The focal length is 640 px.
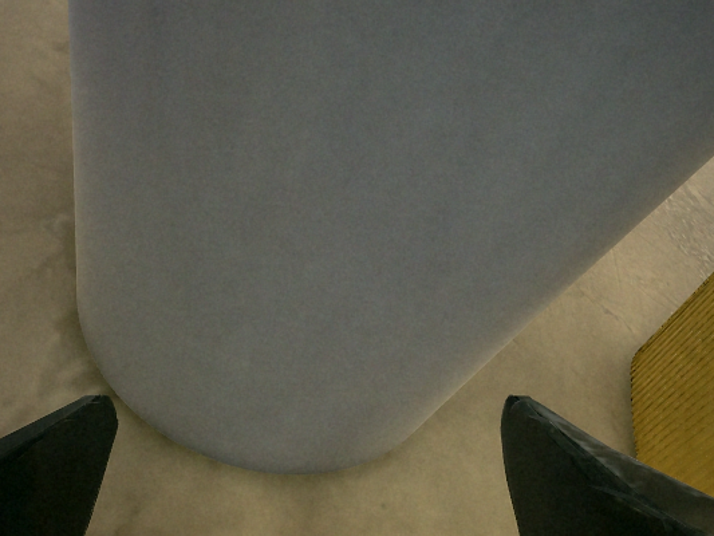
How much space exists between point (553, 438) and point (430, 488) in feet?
0.643

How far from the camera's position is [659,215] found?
22.00 inches

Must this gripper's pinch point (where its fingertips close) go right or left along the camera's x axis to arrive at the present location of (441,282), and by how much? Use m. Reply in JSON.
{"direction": "right", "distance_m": 0.034}

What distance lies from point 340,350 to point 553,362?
226 mm

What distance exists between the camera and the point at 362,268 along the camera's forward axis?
0.167 meters

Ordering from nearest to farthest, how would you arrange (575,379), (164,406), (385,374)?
1. (385,374)
2. (164,406)
3. (575,379)

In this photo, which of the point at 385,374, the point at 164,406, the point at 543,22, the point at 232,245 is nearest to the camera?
the point at 543,22

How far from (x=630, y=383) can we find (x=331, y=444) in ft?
0.754

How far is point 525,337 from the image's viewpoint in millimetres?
390

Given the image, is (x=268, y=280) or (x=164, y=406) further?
(x=164, y=406)

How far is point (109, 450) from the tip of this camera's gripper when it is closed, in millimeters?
47

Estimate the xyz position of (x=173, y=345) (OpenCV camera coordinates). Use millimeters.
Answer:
(-62, 26, 219)

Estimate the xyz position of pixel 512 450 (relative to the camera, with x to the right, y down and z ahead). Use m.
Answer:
(0.034, 0.040, 0.140)

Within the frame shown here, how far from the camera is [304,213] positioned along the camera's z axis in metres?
0.156

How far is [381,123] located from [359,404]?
0.401 feet

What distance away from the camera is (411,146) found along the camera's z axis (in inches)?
5.34

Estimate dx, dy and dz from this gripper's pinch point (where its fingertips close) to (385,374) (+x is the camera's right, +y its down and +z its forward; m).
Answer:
(0.021, 0.009, 0.068)

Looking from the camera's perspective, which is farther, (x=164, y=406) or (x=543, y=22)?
(x=164, y=406)

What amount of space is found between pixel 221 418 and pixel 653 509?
0.181 metres

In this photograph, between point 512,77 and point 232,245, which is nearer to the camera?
point 512,77

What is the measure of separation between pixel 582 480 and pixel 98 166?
0.529ft

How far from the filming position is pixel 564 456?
108 millimetres

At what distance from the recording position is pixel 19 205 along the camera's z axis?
1.051 feet

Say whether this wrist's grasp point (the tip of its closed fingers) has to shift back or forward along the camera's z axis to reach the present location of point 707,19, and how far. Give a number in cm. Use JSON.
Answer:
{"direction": "back", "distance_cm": 2.9}

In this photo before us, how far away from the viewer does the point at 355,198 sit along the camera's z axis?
0.149 meters

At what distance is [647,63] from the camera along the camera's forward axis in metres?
0.120

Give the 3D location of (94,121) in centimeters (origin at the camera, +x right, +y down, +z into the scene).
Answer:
(-7.6, -4.2, 18.6)
